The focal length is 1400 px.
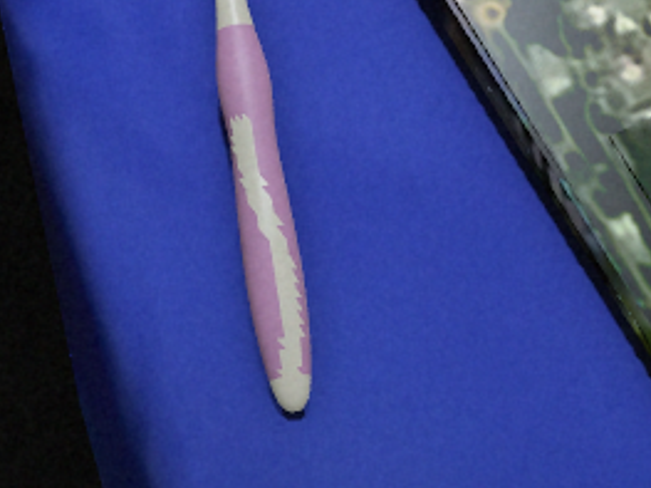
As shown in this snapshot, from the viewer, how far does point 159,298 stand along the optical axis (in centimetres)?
38.4

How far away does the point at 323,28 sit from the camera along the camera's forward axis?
1.348ft

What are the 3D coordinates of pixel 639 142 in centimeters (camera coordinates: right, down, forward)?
(8.4, -2.7, 38.7)

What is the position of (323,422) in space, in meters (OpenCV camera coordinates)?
(-0.001, 0.047, 0.375)

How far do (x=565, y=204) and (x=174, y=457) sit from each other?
126 mm

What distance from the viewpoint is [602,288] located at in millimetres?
389

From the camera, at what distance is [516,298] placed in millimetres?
387

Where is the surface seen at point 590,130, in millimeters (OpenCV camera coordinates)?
(71, -31, 389)

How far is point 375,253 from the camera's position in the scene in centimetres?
39.0

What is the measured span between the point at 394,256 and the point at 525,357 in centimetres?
4.5

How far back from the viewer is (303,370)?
1.220 feet

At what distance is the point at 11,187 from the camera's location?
1.17 metres

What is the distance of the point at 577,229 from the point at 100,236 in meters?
0.13

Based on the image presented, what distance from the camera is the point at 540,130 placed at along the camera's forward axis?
0.39m

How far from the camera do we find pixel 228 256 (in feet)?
1.27

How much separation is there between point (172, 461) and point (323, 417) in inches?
1.66

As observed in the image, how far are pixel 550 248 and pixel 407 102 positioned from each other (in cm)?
5.8

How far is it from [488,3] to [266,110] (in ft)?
0.23
